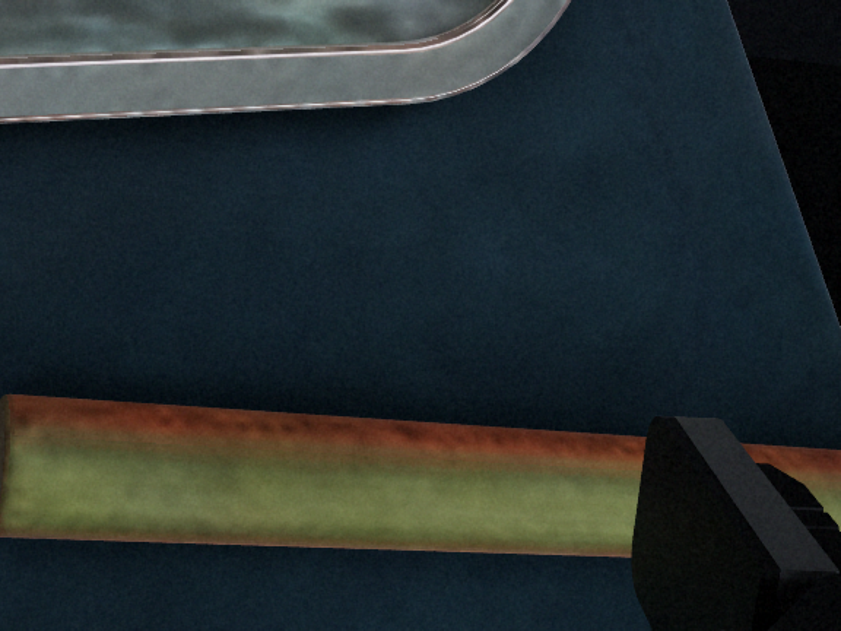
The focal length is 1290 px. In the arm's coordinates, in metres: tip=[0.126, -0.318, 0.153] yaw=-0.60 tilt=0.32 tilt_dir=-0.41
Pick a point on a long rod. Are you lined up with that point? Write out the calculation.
Long rod: pixel (454, 488)
Where the gripper would land: (117, 267)
Offset right in the picture ≈ 0.062 m
Offset up in the picture ≈ -0.040 m
Picture right, in the arm's axes = (cos(yaw), sin(yaw)) = (cos(-0.60), sin(-0.60)) = (0.825, -0.565)
Picture up, in the arm's axes = (-sin(yaw), cos(yaw)) = (0.565, 0.825)
Move = offset right × picture right + offset up × picture up = 0.062 × (0.825, -0.565) + (-0.040) × (0.565, 0.825) = (0.029, -0.068) m
Goal = tip + move = (0.126, -0.318) + (0.029, -0.068) = (0.155, -0.386) m
Distance to move = √(0.029² + (-0.068)²) = 0.074 m
Lined up (within 0.02 m)? 0.074 ≥ 0.02, so no
